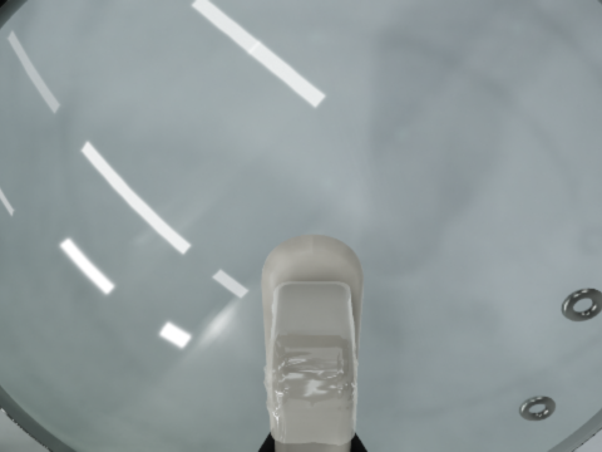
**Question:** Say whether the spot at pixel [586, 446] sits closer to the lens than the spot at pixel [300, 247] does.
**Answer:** No

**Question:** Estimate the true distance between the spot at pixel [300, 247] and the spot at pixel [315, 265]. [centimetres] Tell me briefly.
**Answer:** Roughly 0.7 centimetres.

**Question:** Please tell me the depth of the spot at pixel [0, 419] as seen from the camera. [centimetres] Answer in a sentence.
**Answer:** It's roughly 27.5 centimetres from the lens.

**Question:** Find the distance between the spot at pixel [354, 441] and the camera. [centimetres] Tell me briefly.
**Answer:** Roughly 13.3 centimetres.

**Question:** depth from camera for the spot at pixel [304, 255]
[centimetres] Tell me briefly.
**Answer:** Roughly 13.2 centimetres.

